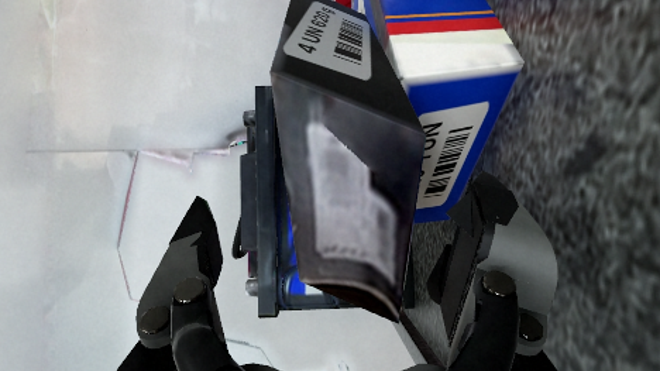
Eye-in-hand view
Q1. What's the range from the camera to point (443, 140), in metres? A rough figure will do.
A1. 0.19 metres.

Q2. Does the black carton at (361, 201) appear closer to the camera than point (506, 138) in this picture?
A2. Yes.

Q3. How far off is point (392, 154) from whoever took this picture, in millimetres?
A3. 128 millimetres.

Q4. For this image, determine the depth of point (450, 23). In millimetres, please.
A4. 178 millimetres.

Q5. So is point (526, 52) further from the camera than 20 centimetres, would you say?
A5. No.

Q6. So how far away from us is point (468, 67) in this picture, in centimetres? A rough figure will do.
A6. 16 centimetres.

